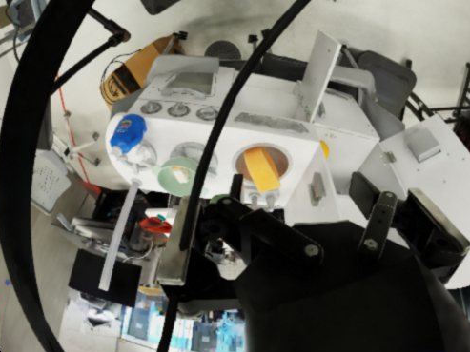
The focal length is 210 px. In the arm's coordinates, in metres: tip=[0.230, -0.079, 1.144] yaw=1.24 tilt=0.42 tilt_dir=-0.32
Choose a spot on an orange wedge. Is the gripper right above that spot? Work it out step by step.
Orange wedge: pixel (257, 167)
Where the gripper would land: (258, 13)
Offset right in the picture ≈ -0.028 m
Offset up in the picture ≈ -0.243 m
Picture right, in the arm's axes = (cos(yaw), sin(yaw)) = (cos(1.24), sin(1.24)) = (0.325, 0.946)
Picture up, in the arm's axes = (-sin(yaw), cos(yaw)) = (-0.946, 0.325)
Move = offset right * picture right + offset up * picture up = -0.028 * (0.325, 0.946) + (-0.243) * (-0.946, 0.325) = (0.221, -0.105) m
New position = tip + move = (0.230, -0.079) + (0.221, -0.105) = (0.451, -0.184) m
Length of the move = sqrt(0.221^2 + (-0.105)^2) = 0.245 m
Lined up (within 0.02 m)? 0.245 >= 0.02, so no
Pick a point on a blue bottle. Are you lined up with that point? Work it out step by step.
Blue bottle: pixel (131, 137)
Where the gripper would land: (258, 13)
Offset right in the picture ≈ -0.297 m
Offset up in the picture ≈ -0.111 m
Picture right, in the arm's axes = (cos(yaw), sin(yaw)) = (cos(1.24), sin(1.24)) = (0.325, 0.946)
Picture up, in the arm's axes = (-sin(yaw), cos(yaw)) = (-0.946, 0.325)
Move = offset right * picture right + offset up * picture up = -0.297 * (0.325, 0.946) + (-0.111) * (-0.946, 0.325) = (0.008, -0.317) m
New position = tip + move = (0.230, -0.079) + (0.008, -0.317) = (0.238, -0.396) m
Length of the move = sqrt(0.008^2 + (-0.317)^2) = 0.317 m
Lined up (within 0.02 m)? 0.317 >= 0.02, so no
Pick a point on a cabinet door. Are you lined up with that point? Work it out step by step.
Cabinet door: pixel (326, 57)
Where the gripper would land: (258, 13)
Offset right in the picture ≈ 0.155 m
Offset up in the picture ≈ -0.030 m
Picture right, in the arm's axes = (cos(yaw), sin(yaw)) = (cos(1.24), sin(1.24)) = (0.325, 0.946)
Picture up, in the arm's axes = (-sin(yaw), cos(yaw)) = (-0.946, 0.325)
Move = offset right * picture right + offset up * picture up = 0.155 * (0.325, 0.946) + (-0.030) * (-0.946, 0.325) = (0.079, 0.137) m
New position = tip + move = (0.230, -0.079) + (0.079, 0.137) = (0.309, 0.058) m
Length of the move = sqrt(0.079^2 + 0.137^2) = 0.158 m
Lined up (within 0.02 m)? 0.158 >= 0.02, so no
